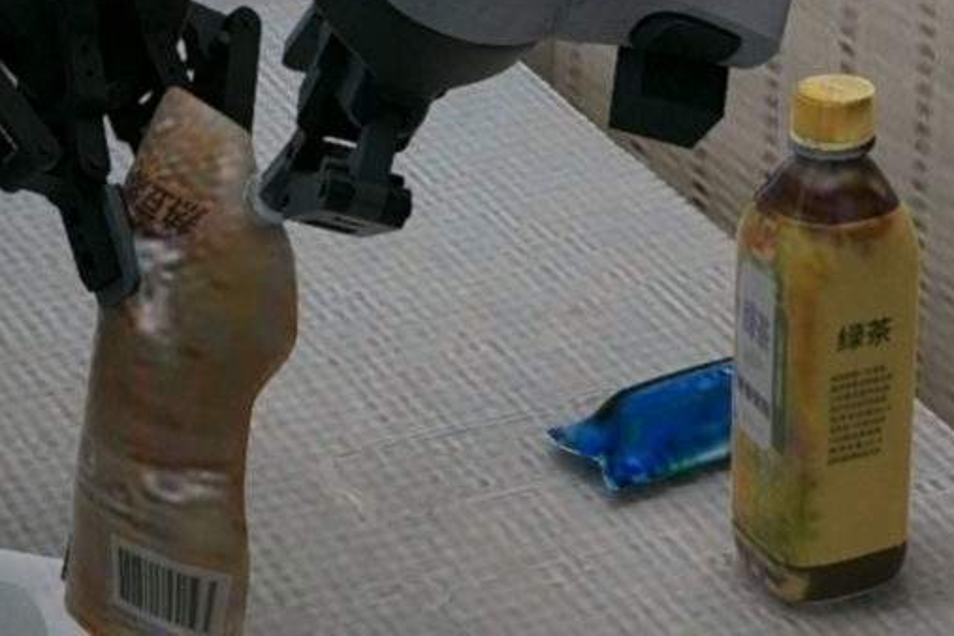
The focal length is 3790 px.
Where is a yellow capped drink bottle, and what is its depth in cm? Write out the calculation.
Position in the image: (804, 454)
Edges: (819, 603), (830, 150)
Size in the image = √((830 - 819)² + (603 - 150)²) = 453 px
Physical size ≈ 18.3 cm
Distance = focal length × physical size / size in the image = 3790 × 18.3 / 453 = 153.1 cm
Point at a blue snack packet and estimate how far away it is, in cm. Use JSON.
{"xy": [665, 428], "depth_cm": 155.8}
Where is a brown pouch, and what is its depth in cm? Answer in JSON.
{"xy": [181, 409], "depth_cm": 124.3}
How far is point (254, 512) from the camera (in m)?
1.532
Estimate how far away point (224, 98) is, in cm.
130.0
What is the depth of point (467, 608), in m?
1.466
